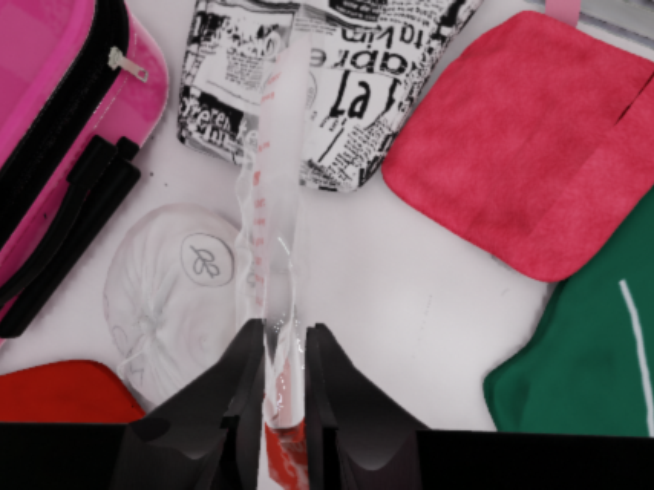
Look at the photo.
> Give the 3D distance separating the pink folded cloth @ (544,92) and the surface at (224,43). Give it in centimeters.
about 26.2cm
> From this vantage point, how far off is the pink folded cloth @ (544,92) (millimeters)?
about 399mm
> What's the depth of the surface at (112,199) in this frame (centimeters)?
about 43.9cm
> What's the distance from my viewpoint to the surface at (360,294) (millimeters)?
about 435mm
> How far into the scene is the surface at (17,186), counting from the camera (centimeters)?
about 36.1cm
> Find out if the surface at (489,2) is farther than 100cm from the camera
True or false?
false
